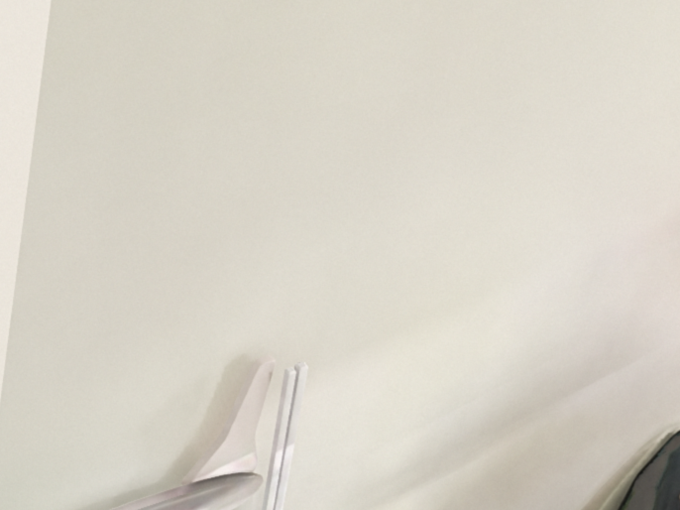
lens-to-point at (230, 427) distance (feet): 7.9
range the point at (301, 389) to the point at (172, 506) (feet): 0.6
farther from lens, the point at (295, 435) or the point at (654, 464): point at (654, 464)
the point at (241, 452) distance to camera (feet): 8.0
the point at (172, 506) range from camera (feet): 7.9
